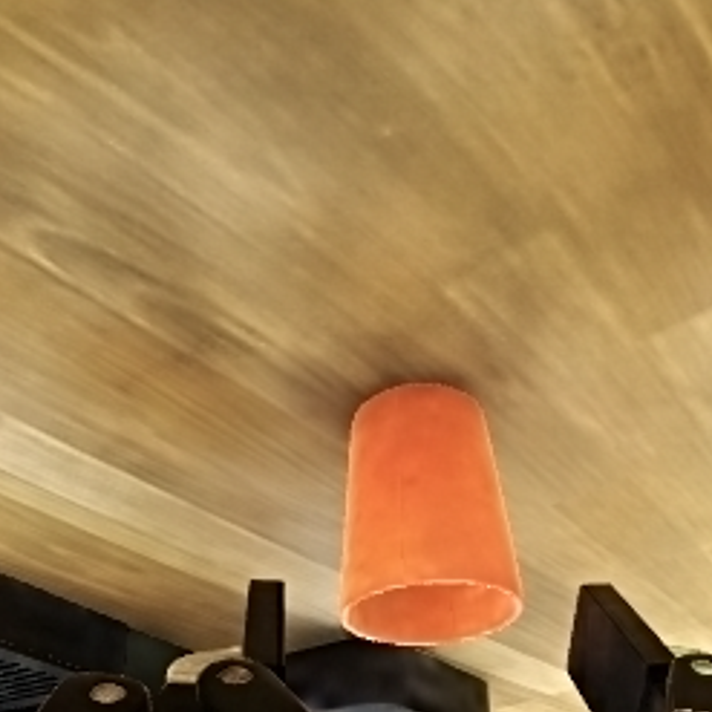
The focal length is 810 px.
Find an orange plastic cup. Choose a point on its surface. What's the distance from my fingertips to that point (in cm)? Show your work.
Where the fingertips would meet: pixel (429, 617), depth ≈ 16.9 cm
Orange plastic cup: pixel (459, 586), depth ≈ 19.4 cm
Forward = object depth - fingertip depth = 19.4 - 16.9 = 2.5 cm
Right of the fingertips ≈ 1.1 cm
Down from the fingertips ≈ -0.3 cm
Straight-line distance = √(forward² + right² + down²) = √(2.5² + 1.1² + (-0.3)²) = 2.7 cm
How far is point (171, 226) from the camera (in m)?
0.147
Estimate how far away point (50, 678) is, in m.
0.305
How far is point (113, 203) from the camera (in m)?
0.141
